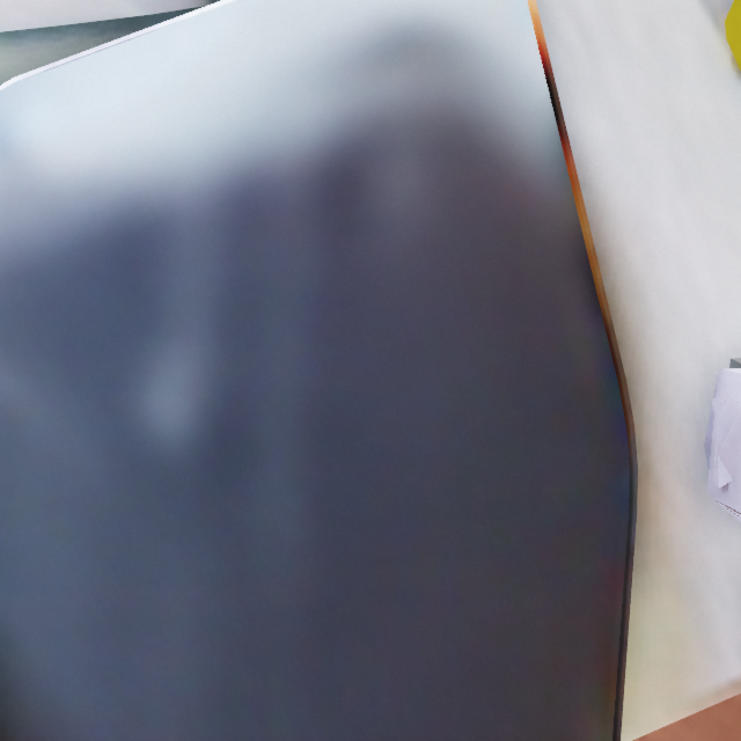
jaw tip to the spot at pixel (189, 41) distance	4.5 cm
the spot at pixel (215, 152) distance from fingertips	3.4 cm
pre-approach fingertip alignment for the spot at pixel (217, 101)	left: 1.0 cm; up: 3.7 cm
